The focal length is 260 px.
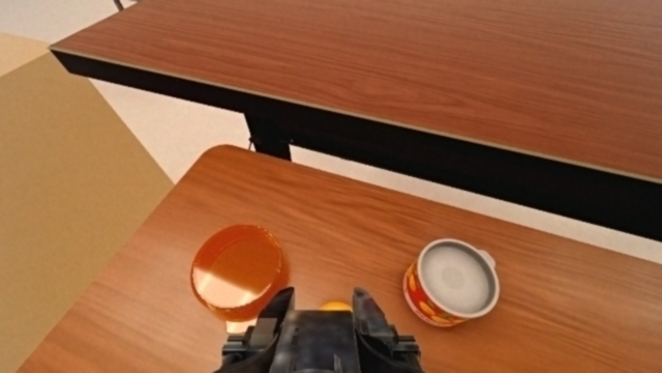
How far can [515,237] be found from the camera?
29.4 cm

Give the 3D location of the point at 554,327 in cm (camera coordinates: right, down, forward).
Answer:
(21.1, 13.3, 24.0)

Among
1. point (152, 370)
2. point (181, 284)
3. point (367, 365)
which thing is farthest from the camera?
point (181, 284)

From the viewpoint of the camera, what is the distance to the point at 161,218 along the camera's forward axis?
0.30 meters

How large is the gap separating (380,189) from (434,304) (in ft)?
0.52

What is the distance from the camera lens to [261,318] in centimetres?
13.7

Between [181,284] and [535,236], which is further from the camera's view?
[535,236]

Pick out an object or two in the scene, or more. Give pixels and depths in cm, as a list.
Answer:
- orange pot [242, 275]: 22.5 cm

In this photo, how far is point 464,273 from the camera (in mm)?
222

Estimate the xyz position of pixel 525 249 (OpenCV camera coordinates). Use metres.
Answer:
(0.218, 0.070, 0.286)

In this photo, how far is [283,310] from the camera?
0.473ft

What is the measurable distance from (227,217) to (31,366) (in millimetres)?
194

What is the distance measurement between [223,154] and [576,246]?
45.0 centimetres

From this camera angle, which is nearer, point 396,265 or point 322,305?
point 322,305

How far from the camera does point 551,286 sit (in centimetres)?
26.3

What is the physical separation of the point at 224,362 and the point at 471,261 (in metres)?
0.21

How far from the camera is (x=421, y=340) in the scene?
23.2 centimetres

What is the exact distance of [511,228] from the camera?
30.1cm
